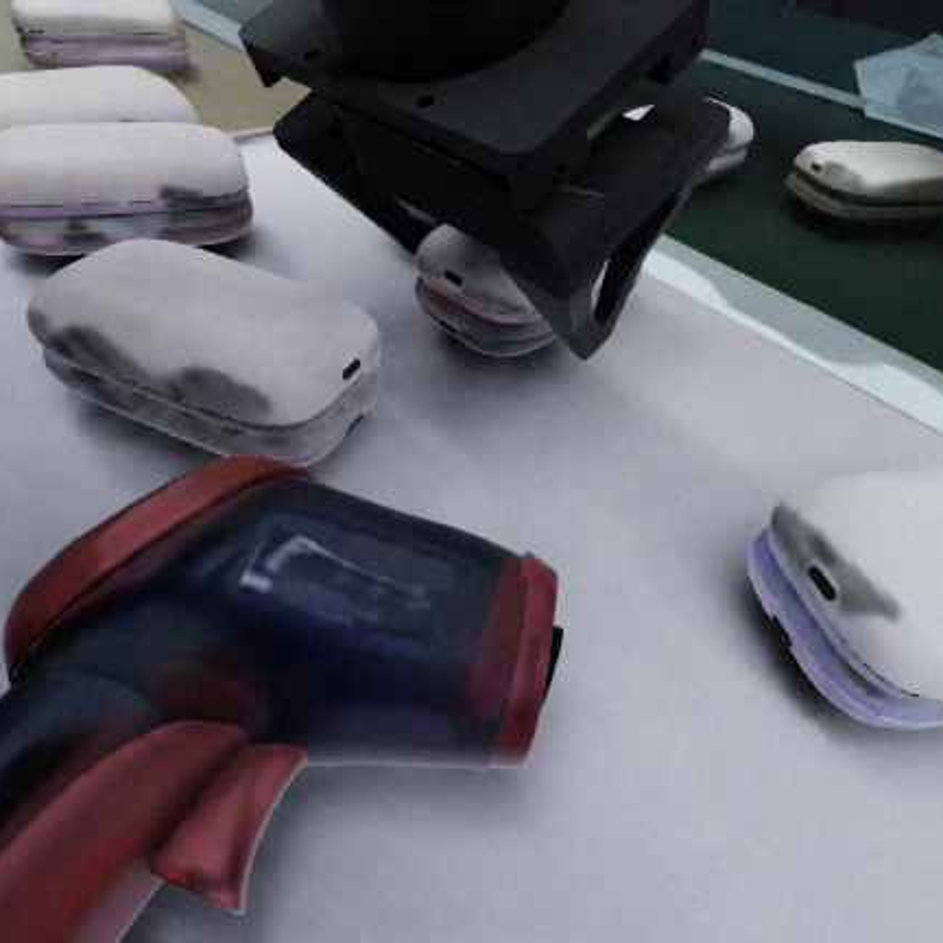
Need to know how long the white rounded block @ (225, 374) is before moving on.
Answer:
9.0cm
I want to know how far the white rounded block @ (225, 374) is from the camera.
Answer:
15.4cm
